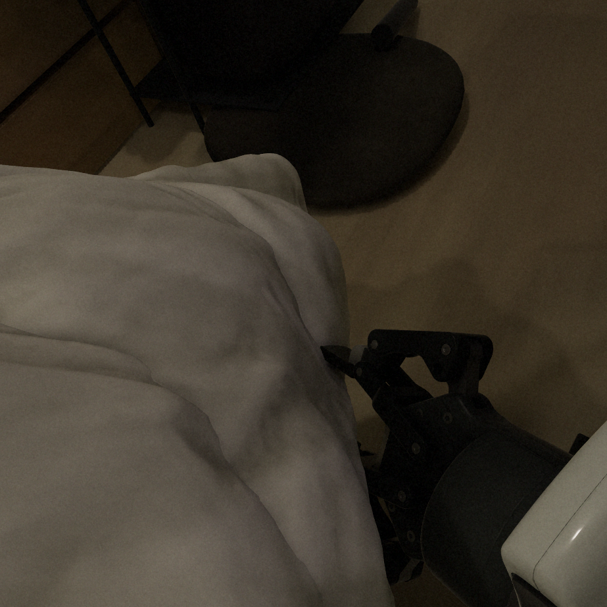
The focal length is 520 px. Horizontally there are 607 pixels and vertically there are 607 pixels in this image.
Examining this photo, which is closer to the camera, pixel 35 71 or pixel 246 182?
pixel 246 182

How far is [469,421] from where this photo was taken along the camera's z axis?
0.231 m

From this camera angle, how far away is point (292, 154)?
1195 mm

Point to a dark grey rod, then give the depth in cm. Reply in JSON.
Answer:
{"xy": [391, 18], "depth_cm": 132.0}

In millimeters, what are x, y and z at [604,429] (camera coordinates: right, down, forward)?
(82, 35, 146)

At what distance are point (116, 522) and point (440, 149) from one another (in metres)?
1.232

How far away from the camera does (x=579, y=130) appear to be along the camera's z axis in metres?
1.149

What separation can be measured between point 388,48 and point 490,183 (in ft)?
1.530

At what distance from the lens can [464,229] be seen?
1.070 m

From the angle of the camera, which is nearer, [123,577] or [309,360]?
[123,577]

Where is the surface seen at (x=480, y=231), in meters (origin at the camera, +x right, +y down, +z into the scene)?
(0.352, -0.144, 1.058)

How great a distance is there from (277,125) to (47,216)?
42.66 inches

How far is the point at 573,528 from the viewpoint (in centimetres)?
12.9

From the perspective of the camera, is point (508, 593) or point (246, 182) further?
point (246, 182)

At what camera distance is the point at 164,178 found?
44.4cm

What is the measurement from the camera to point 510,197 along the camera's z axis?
42.85 inches

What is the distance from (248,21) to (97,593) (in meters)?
1.265

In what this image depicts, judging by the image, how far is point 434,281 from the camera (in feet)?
3.331
